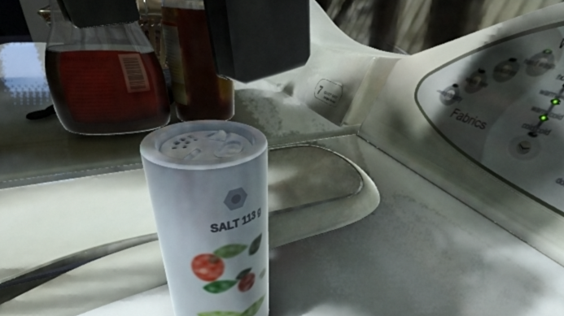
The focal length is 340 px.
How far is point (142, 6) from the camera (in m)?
0.410
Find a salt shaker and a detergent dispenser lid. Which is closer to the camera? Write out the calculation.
Salt shaker: pixel (188, 158), depth ≈ 10.6 cm
Detergent dispenser lid: pixel (56, 225), depth ≈ 18.2 cm
Compare the depths: 10.6 < 18.2
Answer: salt shaker
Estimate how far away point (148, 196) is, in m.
0.216
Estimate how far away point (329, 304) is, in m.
0.169
